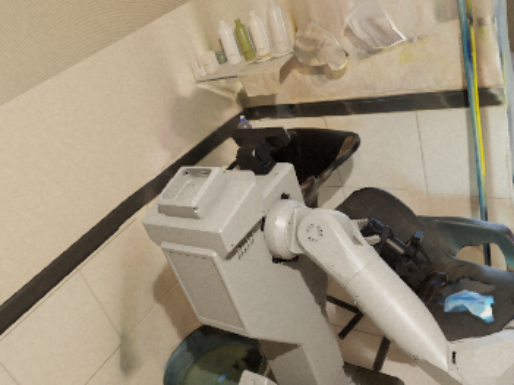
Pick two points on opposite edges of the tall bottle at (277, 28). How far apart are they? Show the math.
True size ≈ 22.0 cm
Endpoints: (270, 0), (284, 52)
Size in pixels = √((284 - 270)² + (52 - 0)²) = 54 px
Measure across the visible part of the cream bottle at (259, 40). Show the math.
True size ≈ 20.1 cm
Endpoints: (251, 11), (265, 58)
Size in pixels = √((265 - 251)² + (58 - 11)²) = 49 px
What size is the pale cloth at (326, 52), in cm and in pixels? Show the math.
True size ≈ 24.2 cm
Endpoints: (296, 37), (347, 62)
Size in pixels = √((347 - 296)² + (62 - 37)²) = 57 px
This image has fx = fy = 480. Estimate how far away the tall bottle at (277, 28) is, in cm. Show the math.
Distance = focal length × true size / size in pixels = 480 × 22.0 / 54 = 195.6 cm
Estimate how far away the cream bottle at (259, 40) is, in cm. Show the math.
Distance = focal length × true size / size in pixels = 480 × 20.1 / 49 = 196.9 cm
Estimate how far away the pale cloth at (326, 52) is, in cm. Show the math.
Distance = focal length × true size / size in pixels = 480 × 24.2 / 57 = 203.8 cm
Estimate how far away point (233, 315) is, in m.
1.174
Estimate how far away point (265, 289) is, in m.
1.216
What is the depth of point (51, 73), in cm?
171.1
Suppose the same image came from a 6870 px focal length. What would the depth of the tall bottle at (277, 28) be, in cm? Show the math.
Distance = focal length × true size / size in pixels = 6870 × 22.0 / 54 = 2798.9 cm
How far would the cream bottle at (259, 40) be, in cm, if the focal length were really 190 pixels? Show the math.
Distance = focal length × true size / size in pixels = 190 × 20.1 / 49 = 77.9 cm
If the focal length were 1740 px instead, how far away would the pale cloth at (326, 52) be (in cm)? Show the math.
Distance = focal length × true size / size in pixels = 1740 × 24.2 / 57 = 738.7 cm
